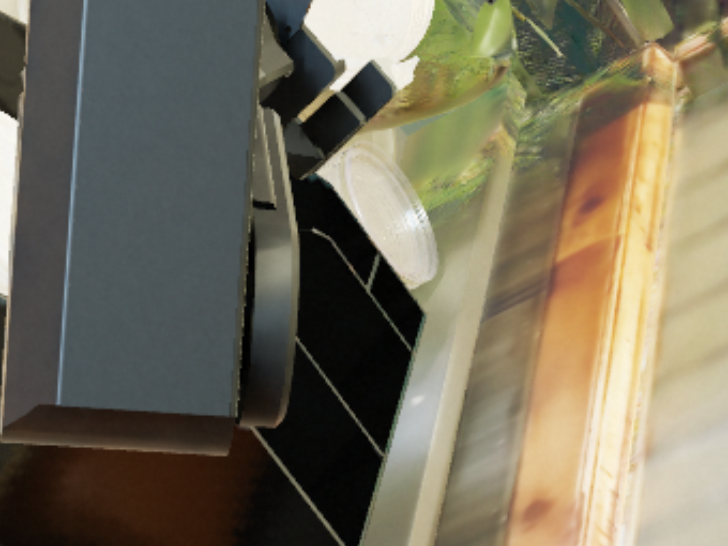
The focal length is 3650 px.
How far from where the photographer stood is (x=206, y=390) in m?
1.321

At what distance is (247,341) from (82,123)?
4.05 inches

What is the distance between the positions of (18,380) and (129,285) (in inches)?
2.18

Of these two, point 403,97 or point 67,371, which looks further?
point 403,97

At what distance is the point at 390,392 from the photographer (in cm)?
183.0

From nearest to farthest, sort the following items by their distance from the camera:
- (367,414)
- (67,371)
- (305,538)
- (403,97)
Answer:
(67,371) → (305,538) → (367,414) → (403,97)

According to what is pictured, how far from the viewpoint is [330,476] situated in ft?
5.834

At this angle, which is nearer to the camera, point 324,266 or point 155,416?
point 155,416

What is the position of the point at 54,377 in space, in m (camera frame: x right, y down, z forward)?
(-0.112, 0.038, 1.318)

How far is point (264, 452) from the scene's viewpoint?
5.443 ft

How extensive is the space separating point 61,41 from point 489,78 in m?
0.946

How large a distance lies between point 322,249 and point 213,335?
52.1cm

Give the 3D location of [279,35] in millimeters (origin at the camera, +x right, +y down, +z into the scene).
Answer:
(-40, -111, 1712)

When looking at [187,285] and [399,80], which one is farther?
[399,80]

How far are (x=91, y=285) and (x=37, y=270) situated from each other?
0.023 metres

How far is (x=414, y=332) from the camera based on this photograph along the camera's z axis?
1880 mm

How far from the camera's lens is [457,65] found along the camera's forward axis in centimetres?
222.3

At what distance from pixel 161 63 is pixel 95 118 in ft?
0.103

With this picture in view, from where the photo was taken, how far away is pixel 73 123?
131.6 centimetres

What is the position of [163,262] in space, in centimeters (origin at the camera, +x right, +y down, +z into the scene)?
(-7.2, -0.4, 131.8)

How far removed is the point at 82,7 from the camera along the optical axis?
4.316ft

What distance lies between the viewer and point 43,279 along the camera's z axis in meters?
1.323

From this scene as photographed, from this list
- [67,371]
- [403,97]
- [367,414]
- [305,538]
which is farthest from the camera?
[403,97]
